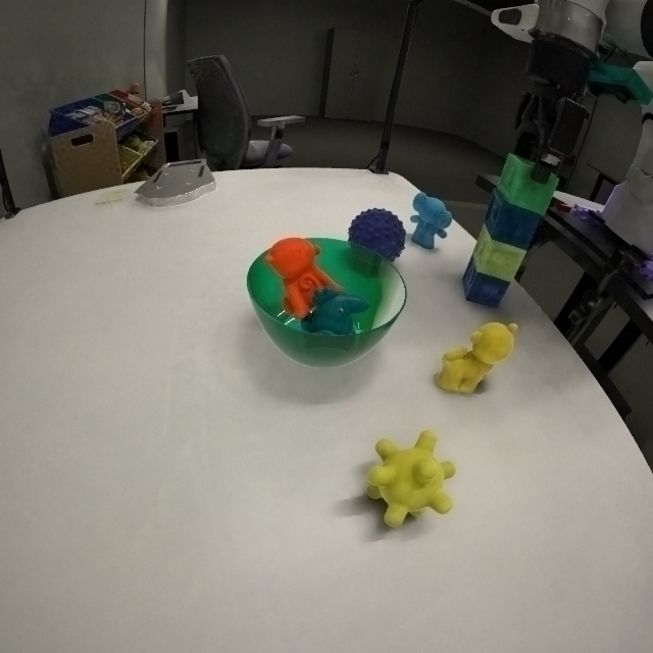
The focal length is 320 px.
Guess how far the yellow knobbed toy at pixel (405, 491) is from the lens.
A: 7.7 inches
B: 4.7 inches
A: 7.7 inches
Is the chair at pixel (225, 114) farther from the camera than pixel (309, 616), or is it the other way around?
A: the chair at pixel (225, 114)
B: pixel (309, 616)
A: the chair at pixel (225, 114)
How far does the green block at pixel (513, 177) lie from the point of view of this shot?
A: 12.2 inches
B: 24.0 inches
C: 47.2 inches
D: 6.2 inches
A: 12.2 inches
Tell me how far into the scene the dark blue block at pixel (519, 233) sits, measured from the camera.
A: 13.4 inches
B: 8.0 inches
A: 13.4 inches
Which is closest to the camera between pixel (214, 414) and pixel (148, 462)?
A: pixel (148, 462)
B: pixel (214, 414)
A: pixel (148, 462)
